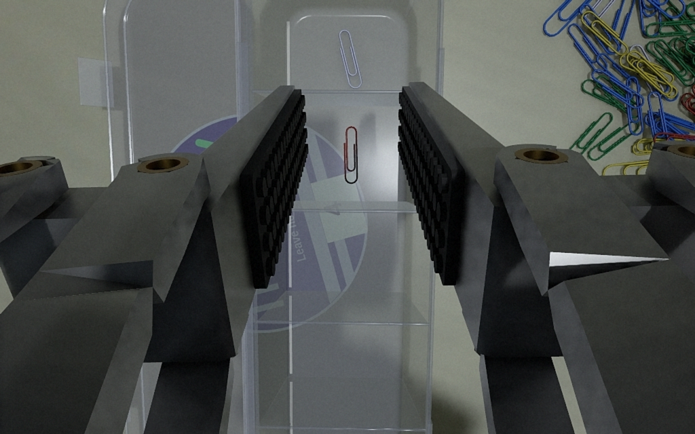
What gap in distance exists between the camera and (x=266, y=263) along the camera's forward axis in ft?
0.247

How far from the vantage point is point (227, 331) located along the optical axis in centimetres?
6.1

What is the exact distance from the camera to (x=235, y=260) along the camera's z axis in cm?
6.4

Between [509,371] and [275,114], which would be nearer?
[509,371]

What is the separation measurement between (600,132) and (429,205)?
0.713 feet

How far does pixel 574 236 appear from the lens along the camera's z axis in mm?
36

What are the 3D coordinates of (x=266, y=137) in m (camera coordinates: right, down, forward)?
(-0.015, -0.015, 0.086)

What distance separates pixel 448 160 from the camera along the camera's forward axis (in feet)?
0.232

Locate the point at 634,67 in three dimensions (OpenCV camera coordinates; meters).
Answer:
(0.153, -0.080, 0.243)

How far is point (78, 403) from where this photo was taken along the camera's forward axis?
22 millimetres

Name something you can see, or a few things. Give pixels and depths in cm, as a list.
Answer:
- yellow paper clip [653, 70]: 24.3 cm
- blue paper clip [653, 127]: 24.7 cm

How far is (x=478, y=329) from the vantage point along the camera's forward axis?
61 mm

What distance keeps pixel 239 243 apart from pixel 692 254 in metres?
0.058

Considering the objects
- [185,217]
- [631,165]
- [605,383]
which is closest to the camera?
[605,383]

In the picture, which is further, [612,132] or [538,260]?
[612,132]

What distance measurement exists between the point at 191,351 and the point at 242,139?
0.124 ft

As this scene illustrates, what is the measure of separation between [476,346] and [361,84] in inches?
8.24

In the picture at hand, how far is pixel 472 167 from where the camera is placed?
65 millimetres
